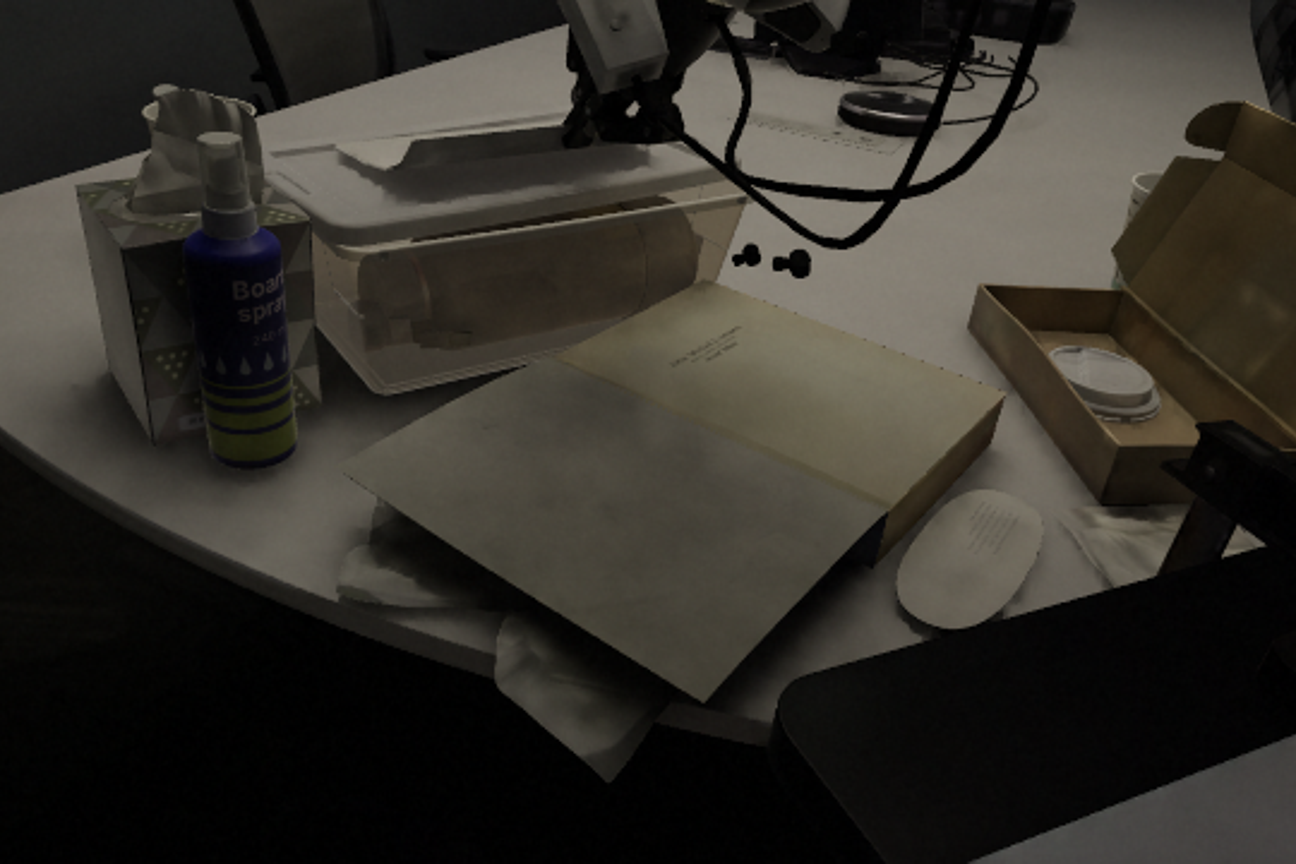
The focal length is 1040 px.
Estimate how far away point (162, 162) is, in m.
0.61
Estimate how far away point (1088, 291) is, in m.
0.85
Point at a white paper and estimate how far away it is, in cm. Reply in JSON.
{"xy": [450, 145], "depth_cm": 67.9}
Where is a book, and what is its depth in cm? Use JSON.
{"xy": [721, 526], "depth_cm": 53.7}
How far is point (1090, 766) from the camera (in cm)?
28.7
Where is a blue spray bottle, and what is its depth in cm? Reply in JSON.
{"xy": [229, 306], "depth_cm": 56.3}
